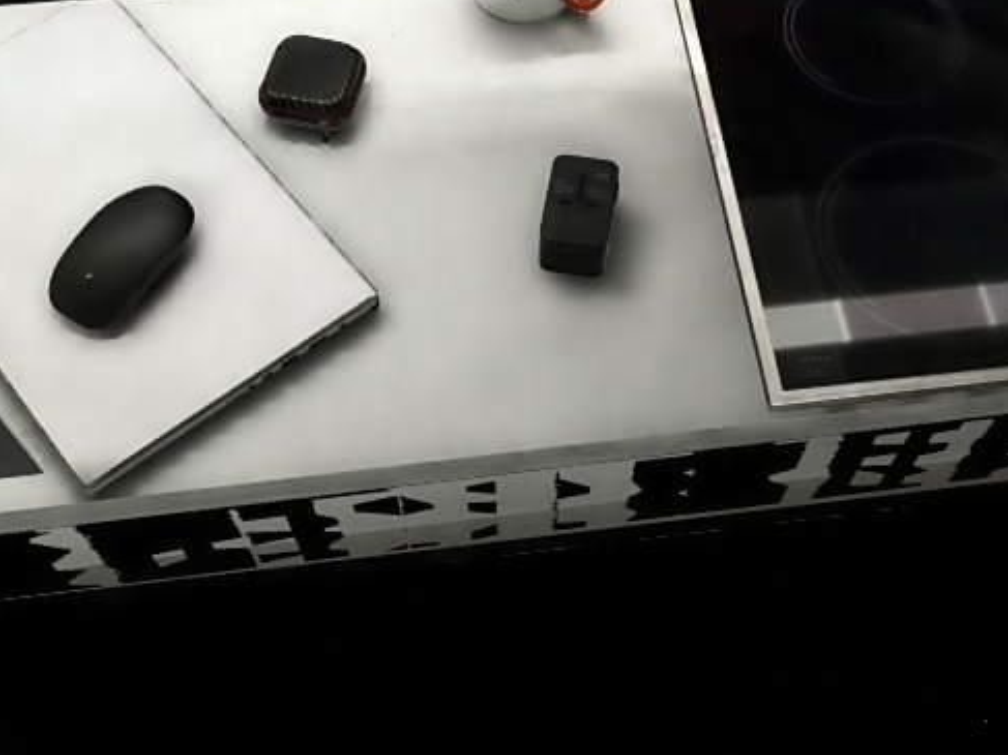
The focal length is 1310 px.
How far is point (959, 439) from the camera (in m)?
0.840
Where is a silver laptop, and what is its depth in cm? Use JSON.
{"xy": [13, 170], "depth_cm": 94.0}
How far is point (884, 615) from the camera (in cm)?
142.2
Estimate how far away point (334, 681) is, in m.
1.133
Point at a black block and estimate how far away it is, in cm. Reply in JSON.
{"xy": [572, 191], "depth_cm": 92.0}
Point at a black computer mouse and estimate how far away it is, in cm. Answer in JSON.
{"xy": [100, 272], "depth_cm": 87.1}
